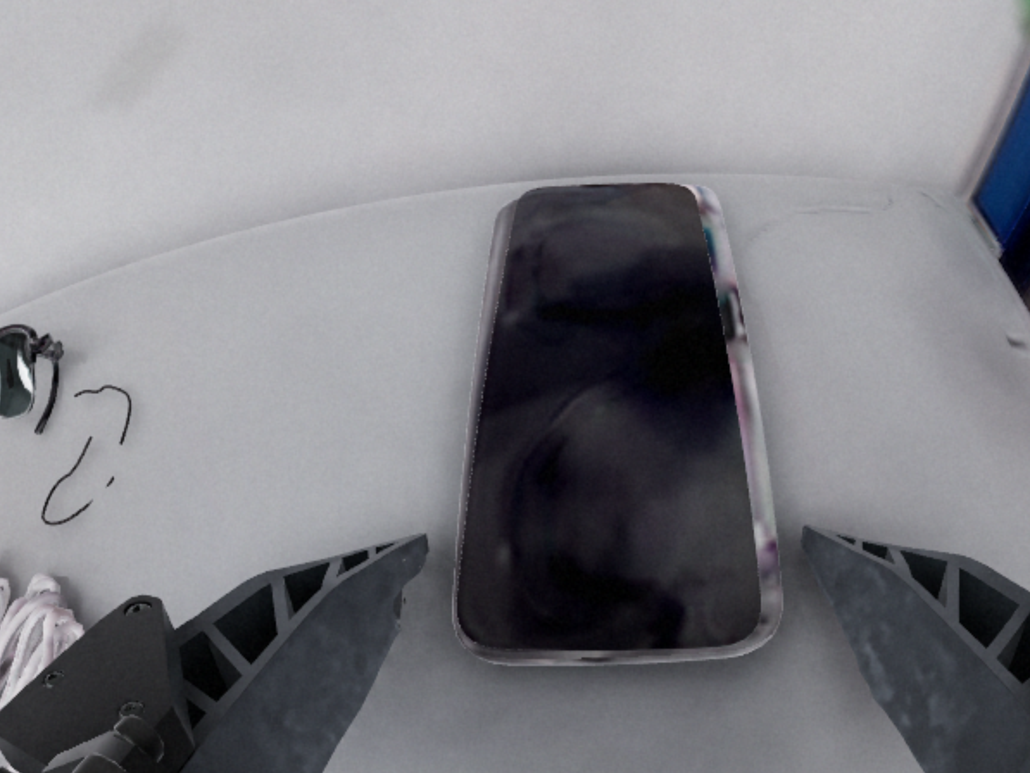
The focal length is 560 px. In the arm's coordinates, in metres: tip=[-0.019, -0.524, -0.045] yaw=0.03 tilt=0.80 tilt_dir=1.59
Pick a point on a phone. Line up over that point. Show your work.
Phone: pixel (654, 375)
Going straight down, the gripper lands at: (615, 549)
Offset right in the picture: about 0.010 m
Offset up in the picture: about 0.042 m
Picture right, in the arm's axes = (cos(yaw), sin(yaw)) = (cos(0.03), sin(0.03)) = (1.000, 0.030)
Picture up, in the arm's axes = (-sin(yaw), cos(yaw)) = (-0.030, 1.000)
Move = offset right * picture right + offset up * picture up = 0.010 * (1.000, 0.030) + 0.042 * (-0.030, 1.000) = (0.009, 0.042) m
New position = tip + move = (-0.019, -0.524) + (0.009, 0.042) = (-0.010, -0.482) m
Distance to move = sqrt(0.009^2 + 0.042^2) = 0.043 m
Lined up before the move (within 0.02 m)? 0.043 >= 0.02, so no
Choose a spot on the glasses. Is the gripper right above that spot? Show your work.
Glasses: pixel (7, 389)
Going straight down, the gripper lands at: (615, 549)
Offset right in the picture: about -0.258 m
Offset up in the picture: about 0.054 m
Picture right, in the arm's axes = (cos(yaw), sin(yaw)) = (cos(0.03), sin(0.03)) = (1.000, 0.030)
Picture up, in the arm's axes = (-sin(yaw), cos(yaw)) = (-0.030, 1.000)
Move = offset right * picture right + offset up * picture up = -0.258 * (1.000, 0.030) + 0.054 * (-0.030, 1.000) = (-0.260, 0.046) m
New position = tip + move = (-0.019, -0.524) + (-0.260, 0.046) = (-0.279, -0.478) m
Distance to move = sqrt((-0.260)^2 + 0.046^2) = 0.264 m
Lined up (within 0.02 m)? 0.264 >= 0.02, so no
